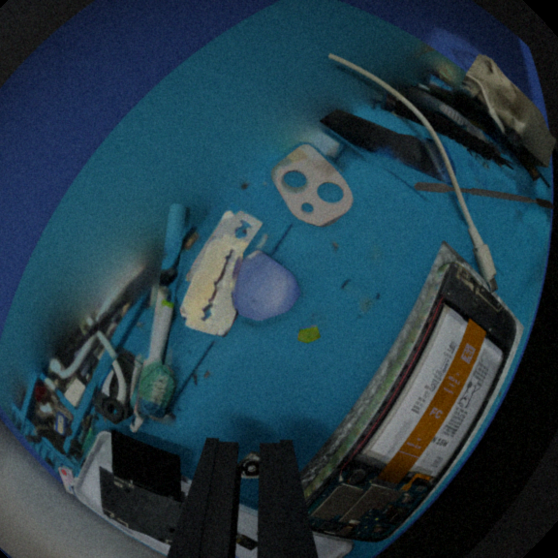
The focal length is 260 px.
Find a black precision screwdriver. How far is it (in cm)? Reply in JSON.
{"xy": [472, 139], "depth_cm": 11.3}
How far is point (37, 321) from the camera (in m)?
0.112
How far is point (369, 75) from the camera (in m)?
0.113
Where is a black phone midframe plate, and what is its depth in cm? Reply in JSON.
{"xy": [145, 471], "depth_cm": 9.5}
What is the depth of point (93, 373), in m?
0.110
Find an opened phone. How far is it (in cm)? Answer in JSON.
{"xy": [417, 435], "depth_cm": 9.6}
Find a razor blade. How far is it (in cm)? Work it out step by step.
Pixel: (231, 237)
Edges: (192, 329), (257, 217)
Size in the image = √((257 − 192)² + (329 − 217)²) = 129 px
True size ≈ 5.7 cm
Depth = focal length × true size / size in the image = 260 × 5.7 / 129 = 11.5 cm
